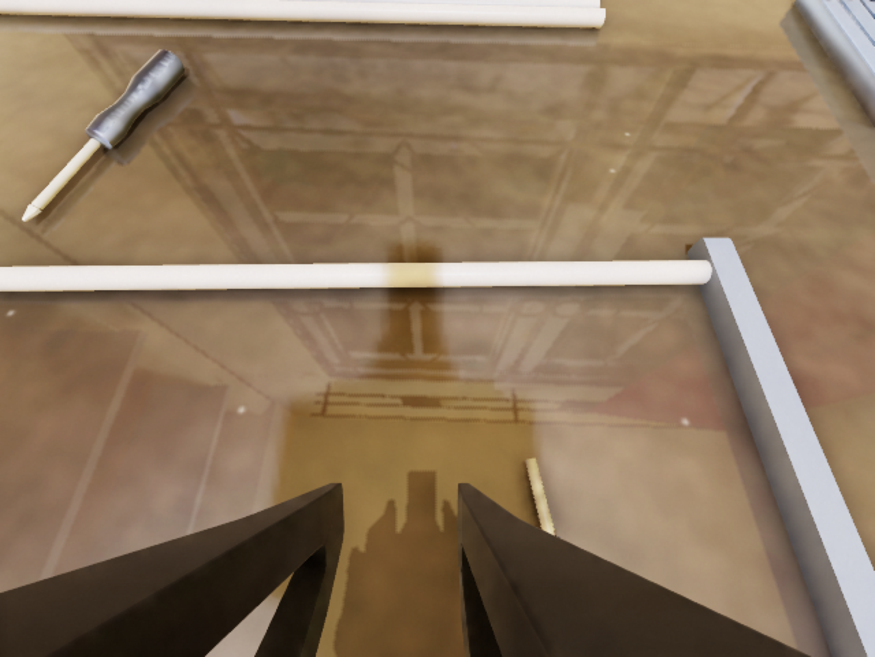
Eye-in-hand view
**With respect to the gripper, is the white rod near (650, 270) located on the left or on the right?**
right

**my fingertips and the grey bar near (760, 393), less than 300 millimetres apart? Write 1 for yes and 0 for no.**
1

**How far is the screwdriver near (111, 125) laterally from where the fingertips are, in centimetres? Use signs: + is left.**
19.0

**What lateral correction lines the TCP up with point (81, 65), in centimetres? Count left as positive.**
24.9

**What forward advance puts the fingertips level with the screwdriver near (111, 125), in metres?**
0.162

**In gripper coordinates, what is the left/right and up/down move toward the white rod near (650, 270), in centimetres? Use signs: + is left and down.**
[-11.4, -5.8]

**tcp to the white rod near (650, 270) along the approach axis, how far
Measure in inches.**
4.2

